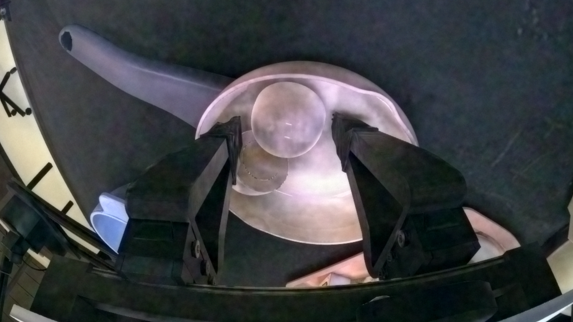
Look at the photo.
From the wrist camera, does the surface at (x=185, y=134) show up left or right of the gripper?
left
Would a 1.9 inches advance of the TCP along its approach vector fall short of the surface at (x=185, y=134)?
nope
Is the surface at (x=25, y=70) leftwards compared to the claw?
yep
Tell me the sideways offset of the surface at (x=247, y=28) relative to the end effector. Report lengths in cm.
2.0 centimeters to the left
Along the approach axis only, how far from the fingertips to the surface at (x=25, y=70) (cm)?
around 7.7 centimeters
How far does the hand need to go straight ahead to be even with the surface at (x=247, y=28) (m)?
around 0.017 meters
